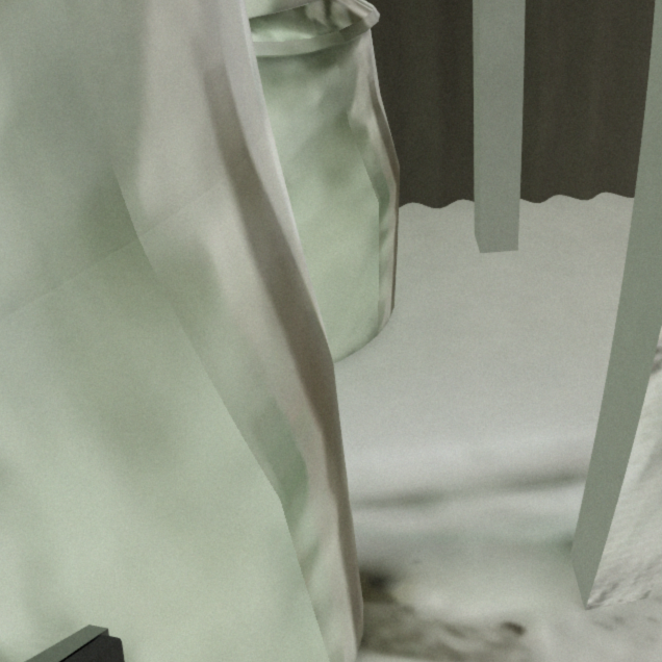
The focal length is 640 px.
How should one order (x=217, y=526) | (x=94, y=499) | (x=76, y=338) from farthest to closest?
(x=217, y=526) > (x=94, y=499) > (x=76, y=338)

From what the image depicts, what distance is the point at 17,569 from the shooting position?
0.20m

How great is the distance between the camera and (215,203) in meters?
0.21

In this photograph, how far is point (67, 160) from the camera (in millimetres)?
159

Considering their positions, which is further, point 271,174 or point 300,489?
point 300,489

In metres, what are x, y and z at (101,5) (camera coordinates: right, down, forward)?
(-0.064, -0.083, 0.149)

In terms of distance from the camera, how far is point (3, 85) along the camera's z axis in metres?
0.14

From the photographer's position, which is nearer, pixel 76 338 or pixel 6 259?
pixel 6 259

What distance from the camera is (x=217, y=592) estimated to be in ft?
0.82

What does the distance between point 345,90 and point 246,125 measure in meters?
0.34

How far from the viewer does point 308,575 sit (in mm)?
302

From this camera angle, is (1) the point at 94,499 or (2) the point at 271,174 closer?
(1) the point at 94,499

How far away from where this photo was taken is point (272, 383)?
0.24 metres

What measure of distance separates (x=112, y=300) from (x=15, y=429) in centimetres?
4.9

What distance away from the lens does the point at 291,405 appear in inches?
10.08

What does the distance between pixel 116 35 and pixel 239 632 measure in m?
0.25

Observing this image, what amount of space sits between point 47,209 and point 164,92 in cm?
4.9

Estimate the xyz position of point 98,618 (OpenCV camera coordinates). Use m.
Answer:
(-0.095, 0.111, 0.227)

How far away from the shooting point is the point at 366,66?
0.56 meters

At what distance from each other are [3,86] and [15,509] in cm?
12.7

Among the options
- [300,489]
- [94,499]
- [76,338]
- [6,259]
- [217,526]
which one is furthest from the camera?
[300,489]

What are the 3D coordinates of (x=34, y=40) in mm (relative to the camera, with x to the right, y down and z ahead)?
(-76, -70, 138)

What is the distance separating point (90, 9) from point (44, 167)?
42mm
